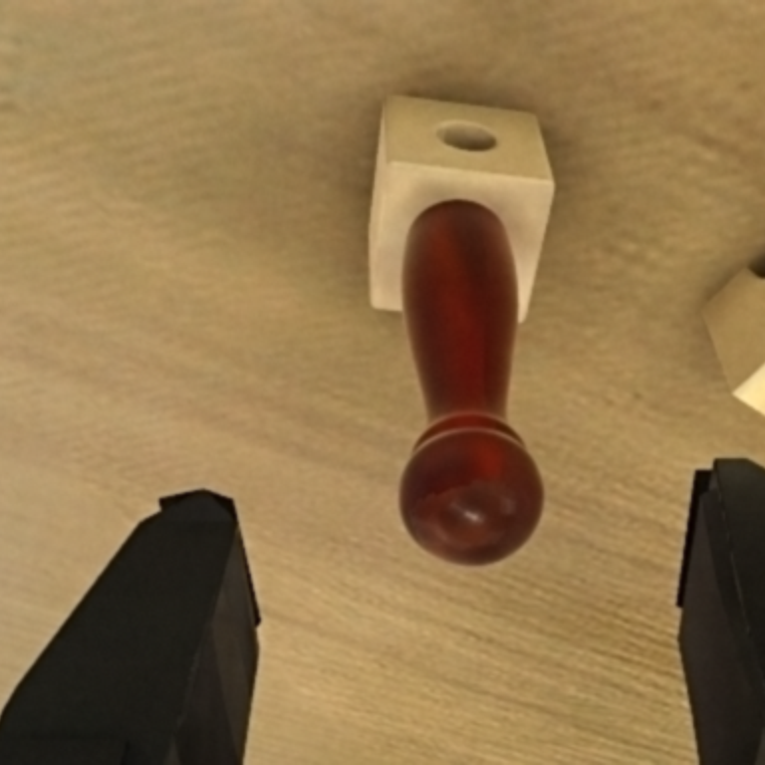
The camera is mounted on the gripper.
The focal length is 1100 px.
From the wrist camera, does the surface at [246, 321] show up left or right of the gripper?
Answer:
Looks like left.
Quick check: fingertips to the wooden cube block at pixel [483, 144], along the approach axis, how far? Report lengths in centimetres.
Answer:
Around 9.2 cm to go.
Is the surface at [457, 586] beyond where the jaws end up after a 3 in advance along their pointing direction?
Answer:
Yes.
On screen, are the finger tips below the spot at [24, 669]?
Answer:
No.
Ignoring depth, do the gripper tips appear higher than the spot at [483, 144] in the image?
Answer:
No.
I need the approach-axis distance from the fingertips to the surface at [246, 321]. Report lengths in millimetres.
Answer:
Something like 103 mm.
